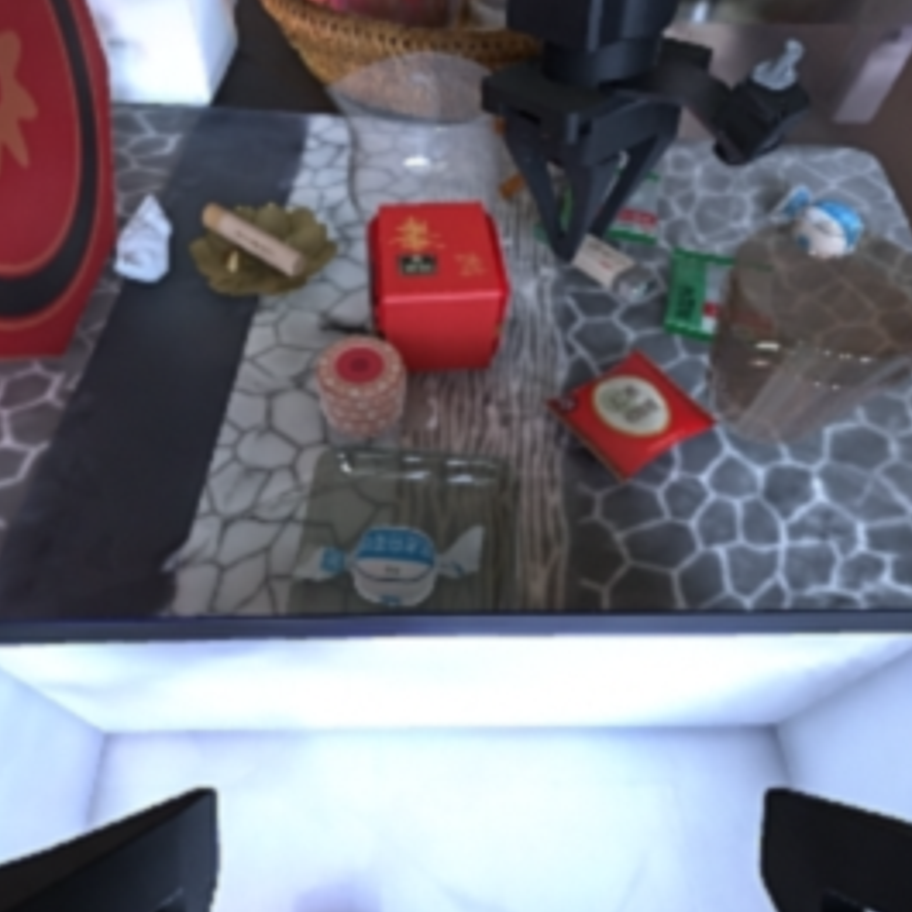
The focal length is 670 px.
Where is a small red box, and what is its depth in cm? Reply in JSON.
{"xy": [435, 290], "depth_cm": 34.0}
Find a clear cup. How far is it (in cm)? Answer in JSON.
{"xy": [834, 321], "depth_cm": 34.7}
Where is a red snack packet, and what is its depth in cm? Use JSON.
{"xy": [634, 421], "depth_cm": 34.9}
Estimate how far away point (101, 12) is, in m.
0.484
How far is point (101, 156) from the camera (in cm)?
42.7
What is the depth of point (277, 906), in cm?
24.3
